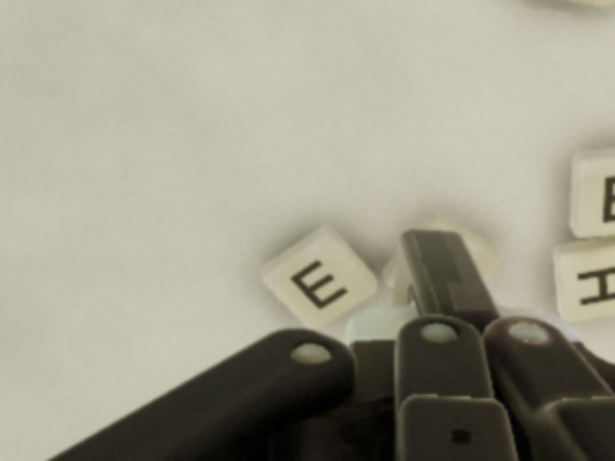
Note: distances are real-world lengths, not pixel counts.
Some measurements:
The point at (100, 8) lies at a distance from the point at (219, 120) of about 0.032 m.
The vector from the point at (67, 372) to the point at (489, 213) has a length of 0.108 m.
Checking the point at (219, 120) against the point at (67, 372), the farther from the camera turns out to be the point at (67, 372).
Looking at the point at (582, 194) and the point at (471, 260), the camera sits closer to the point at (471, 260).
Measured in 3D, the distance from the point at (471, 260) to the point at (373, 311) is 0.023 m.
The photo places the point at (489, 213) at a depth of 0.200 m.
